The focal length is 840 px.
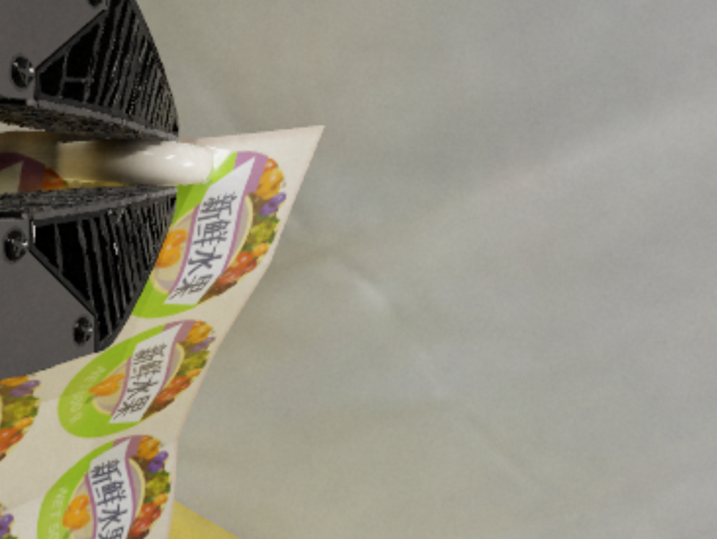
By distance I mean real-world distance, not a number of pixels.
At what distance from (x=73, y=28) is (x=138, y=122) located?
0.095 ft

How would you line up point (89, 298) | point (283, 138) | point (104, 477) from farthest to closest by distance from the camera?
1. point (104, 477)
2. point (283, 138)
3. point (89, 298)

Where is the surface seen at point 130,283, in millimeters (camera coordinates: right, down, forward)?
(-43, 2, 169)

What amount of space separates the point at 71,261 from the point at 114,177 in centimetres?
4.1

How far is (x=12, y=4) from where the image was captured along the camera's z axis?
0.125m

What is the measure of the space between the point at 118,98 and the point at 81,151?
1.34 inches

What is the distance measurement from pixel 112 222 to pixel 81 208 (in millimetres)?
12

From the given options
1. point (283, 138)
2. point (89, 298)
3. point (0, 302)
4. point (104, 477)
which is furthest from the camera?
point (104, 477)

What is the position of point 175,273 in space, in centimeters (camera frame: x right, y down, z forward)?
(-5.0, 0.0, 24.3)

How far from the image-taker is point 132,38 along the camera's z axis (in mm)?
160

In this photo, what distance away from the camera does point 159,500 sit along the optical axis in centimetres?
35.3

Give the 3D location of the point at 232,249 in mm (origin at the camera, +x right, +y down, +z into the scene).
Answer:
(-36, -7, 250)

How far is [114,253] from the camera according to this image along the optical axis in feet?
0.528

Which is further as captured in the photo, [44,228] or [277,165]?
[277,165]

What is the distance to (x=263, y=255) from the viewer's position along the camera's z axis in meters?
0.260

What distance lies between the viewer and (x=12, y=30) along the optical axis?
12.6cm

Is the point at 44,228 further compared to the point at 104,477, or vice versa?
the point at 104,477

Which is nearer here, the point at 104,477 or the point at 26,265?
the point at 26,265

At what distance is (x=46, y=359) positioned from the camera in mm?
143

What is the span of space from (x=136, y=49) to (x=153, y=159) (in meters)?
0.030

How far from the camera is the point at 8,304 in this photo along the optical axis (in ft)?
0.434

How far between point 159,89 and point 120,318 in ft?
0.157

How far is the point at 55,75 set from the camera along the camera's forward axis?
5.48 inches
